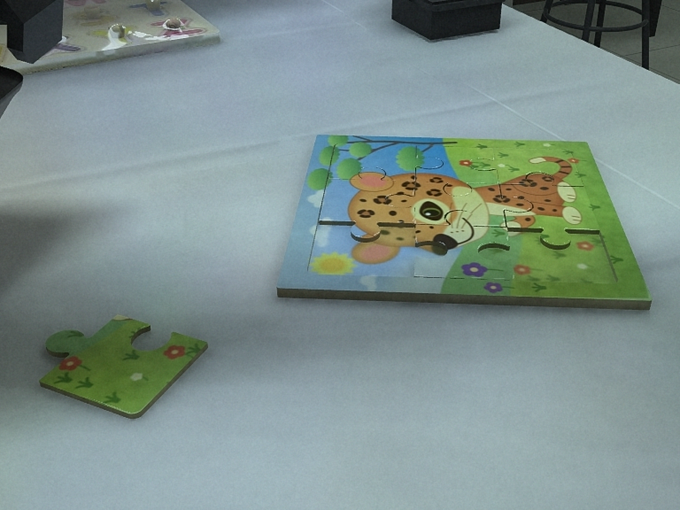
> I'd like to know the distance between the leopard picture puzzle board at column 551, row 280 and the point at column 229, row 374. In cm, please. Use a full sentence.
The vector from the leopard picture puzzle board at column 551, row 280 to the point at column 229, row 374 has a length of 13.2 centimeters.
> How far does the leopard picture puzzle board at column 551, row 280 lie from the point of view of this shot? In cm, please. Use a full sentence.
The camera is separated from the leopard picture puzzle board at column 551, row 280 by 31.4 centimeters.
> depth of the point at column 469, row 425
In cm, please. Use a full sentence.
In camera coordinates, the point at column 469, row 425 has a depth of 25.2 centimeters.
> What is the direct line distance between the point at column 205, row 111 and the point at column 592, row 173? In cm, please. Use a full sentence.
Taking depth into account, the point at column 205, row 111 and the point at column 592, row 173 are 22.5 centimeters apart.
